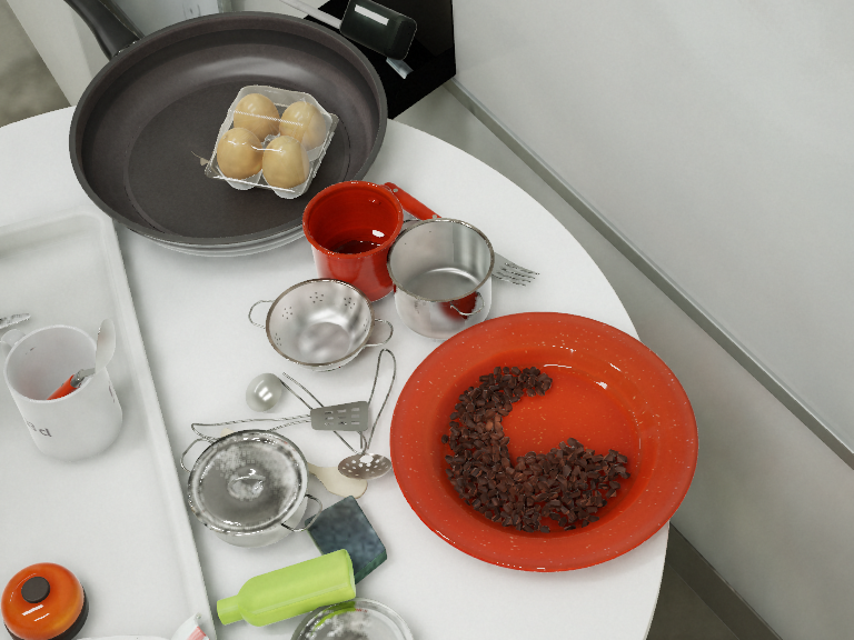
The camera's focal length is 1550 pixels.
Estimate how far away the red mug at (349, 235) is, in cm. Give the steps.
Actual span: about 9.5 cm
Edge pixels: (343, 281), (358, 181)
Apparent span = sqrt((358 - 343)^2 + (281 - 181)^2) = 101 px
Distance from the camera = focal length * actual span / apparent span = 1550 * 9.5 / 101 = 145.8 cm
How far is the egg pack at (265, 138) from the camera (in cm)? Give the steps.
Actual span: about 9.9 cm
Edge pixels: (224, 122), (321, 160)
Apparent span = sqrt((321 - 224)^2 + (160 - 122)^2) = 104 px
Distance from the camera = focal length * actual span / apparent span = 1550 * 9.9 / 104 = 147.5 cm
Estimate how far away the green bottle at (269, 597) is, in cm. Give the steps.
Actual span: about 11.4 cm
Edge pixels: (217, 614), (353, 572)
Apparent span = sqrt((353 - 217)^2 + (614 - 572)^2) = 142 px
Distance from the camera = focal length * actual span / apparent span = 1550 * 11.4 / 142 = 124.4 cm
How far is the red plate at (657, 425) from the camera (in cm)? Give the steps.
Actual span: about 26.1 cm
Edge pixels: (389, 441), (698, 441)
Apparent span = 698 - 389 = 309 px
Distance from the camera = focal length * actual span / apparent span = 1550 * 26.1 / 309 = 130.9 cm
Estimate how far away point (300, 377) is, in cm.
139.3
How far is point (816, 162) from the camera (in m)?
1.30
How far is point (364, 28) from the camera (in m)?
1.74
